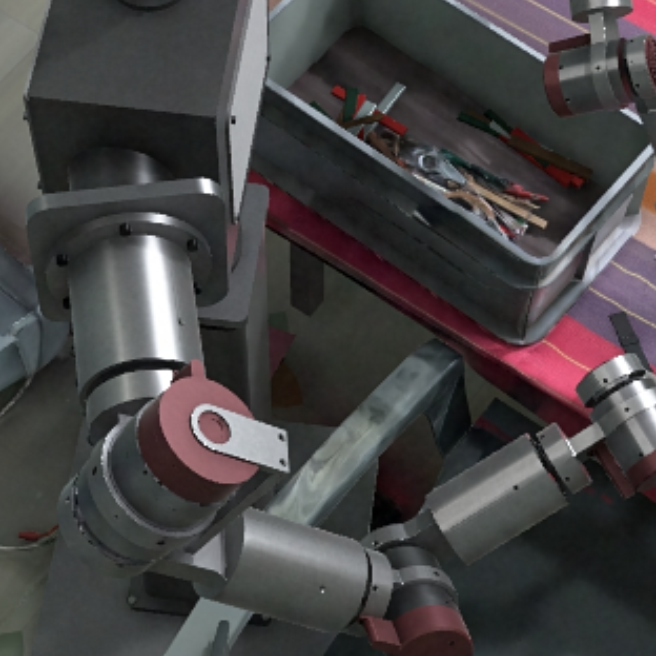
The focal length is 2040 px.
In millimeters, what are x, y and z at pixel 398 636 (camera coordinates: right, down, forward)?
(59, 258, 1721)

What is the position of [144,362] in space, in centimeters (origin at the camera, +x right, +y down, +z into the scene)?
(-14.5, 2.7, 161.8)

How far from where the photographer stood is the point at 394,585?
5.740 ft

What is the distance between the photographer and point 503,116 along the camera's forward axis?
7.710ft

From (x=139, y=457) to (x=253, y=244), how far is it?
0.607 meters

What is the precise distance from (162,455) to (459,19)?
0.915 metres

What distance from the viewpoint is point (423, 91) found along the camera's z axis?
7.757 feet

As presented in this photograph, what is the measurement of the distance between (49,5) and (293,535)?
0.493 meters

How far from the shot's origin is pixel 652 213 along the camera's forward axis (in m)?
2.330

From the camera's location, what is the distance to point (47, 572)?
110.45 inches

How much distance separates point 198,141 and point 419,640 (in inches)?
17.94

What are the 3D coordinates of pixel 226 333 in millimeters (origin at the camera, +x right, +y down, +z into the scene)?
(-104, 5, 2096)

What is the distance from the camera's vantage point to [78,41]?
5.612ft

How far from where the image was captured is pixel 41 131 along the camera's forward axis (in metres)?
1.723

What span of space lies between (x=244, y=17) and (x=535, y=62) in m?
0.537

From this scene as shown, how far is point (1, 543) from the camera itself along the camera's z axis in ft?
9.274

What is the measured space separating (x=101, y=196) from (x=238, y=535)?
296 mm

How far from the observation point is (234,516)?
63.39 inches
